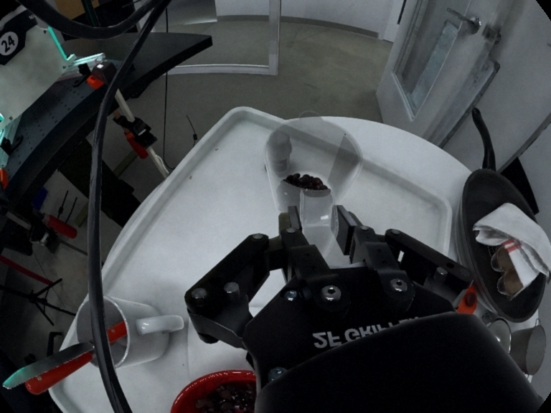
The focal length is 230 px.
### Give the distance from the end effector fingertips to the white cloth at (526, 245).
0.415 meters

